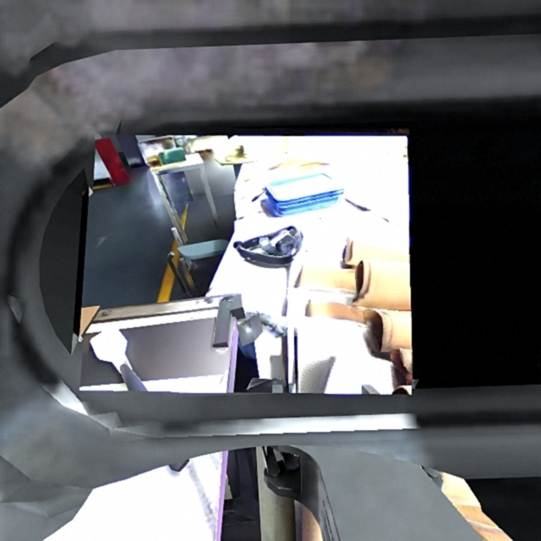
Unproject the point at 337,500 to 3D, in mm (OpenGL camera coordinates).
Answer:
(23, -80, -78)

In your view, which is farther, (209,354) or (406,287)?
(406,287)

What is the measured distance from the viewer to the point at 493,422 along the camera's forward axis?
0.015 meters

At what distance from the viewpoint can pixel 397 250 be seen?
21.05 inches

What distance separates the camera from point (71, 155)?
18mm

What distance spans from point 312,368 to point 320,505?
0.818 feet

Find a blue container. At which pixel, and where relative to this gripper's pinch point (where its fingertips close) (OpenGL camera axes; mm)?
(328,199), offset (179, 378, -677)

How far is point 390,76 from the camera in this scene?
0.016 metres

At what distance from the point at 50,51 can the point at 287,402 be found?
27 mm

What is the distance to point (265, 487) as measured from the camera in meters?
0.272

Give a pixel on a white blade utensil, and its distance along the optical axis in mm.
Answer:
(116, 344), 328 mm

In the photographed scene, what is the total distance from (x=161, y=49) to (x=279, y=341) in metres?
0.439

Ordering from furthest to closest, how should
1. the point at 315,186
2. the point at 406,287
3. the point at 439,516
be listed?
the point at 315,186, the point at 406,287, the point at 439,516

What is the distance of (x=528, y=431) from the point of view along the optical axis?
0.015 metres

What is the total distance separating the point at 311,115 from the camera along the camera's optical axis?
0.061 feet

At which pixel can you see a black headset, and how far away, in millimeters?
(288, 243), 567 millimeters

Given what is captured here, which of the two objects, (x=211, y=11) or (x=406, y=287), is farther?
(x=406, y=287)

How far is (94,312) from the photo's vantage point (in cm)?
38.6

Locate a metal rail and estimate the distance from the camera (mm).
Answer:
[101,317], 384 mm

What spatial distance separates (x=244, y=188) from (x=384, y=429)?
1187 millimetres

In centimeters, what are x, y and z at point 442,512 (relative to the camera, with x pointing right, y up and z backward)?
(5.6, -7.9, -7.4)
